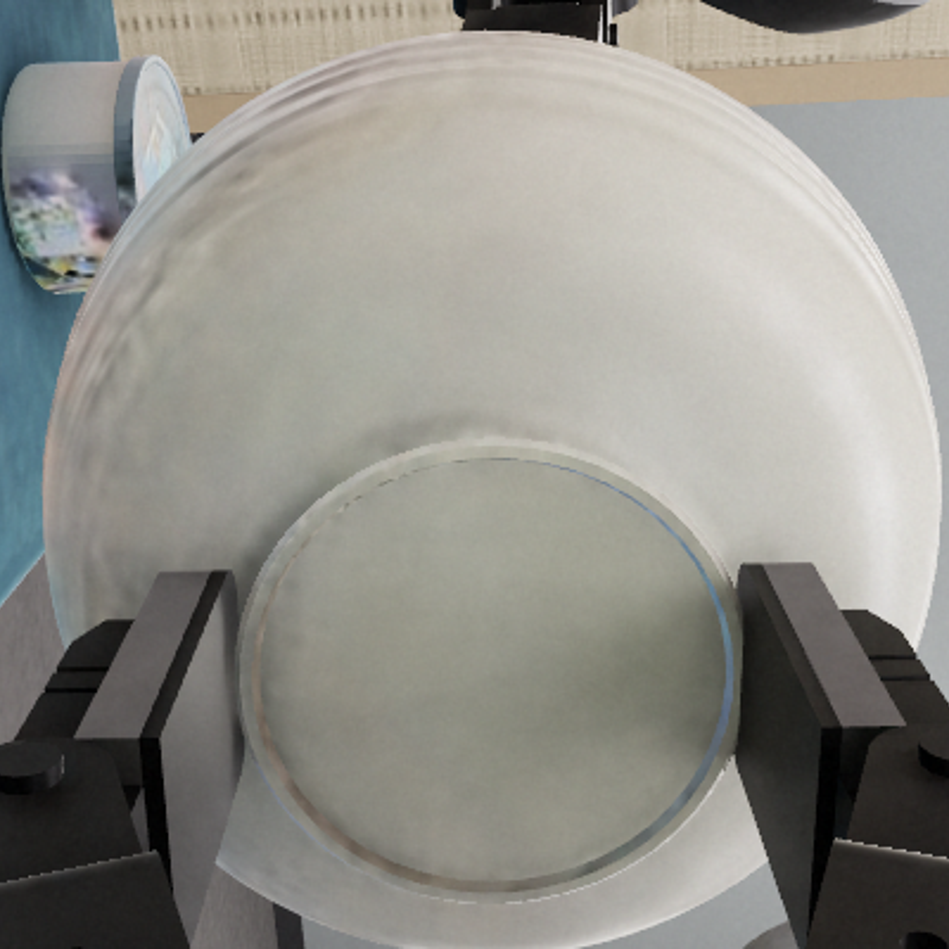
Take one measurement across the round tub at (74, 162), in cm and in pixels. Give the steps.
Actual size ≈ 10.2 cm
Opposite edges: (56, 293), (66, 61)
Size in pixels = √((66 − 56)² + (293 − 61)²) = 232 px
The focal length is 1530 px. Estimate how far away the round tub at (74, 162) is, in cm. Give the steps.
Depth = focal length × actual size / size in pixels = 1530 × 10.2 / 232 = 67.3 cm
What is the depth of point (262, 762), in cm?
15.4
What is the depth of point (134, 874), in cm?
8.9
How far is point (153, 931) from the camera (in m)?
0.084
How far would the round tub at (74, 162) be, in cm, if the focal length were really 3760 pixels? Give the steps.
Depth = focal length × actual size / size in pixels = 3760 × 10.2 / 232 = 165.3 cm
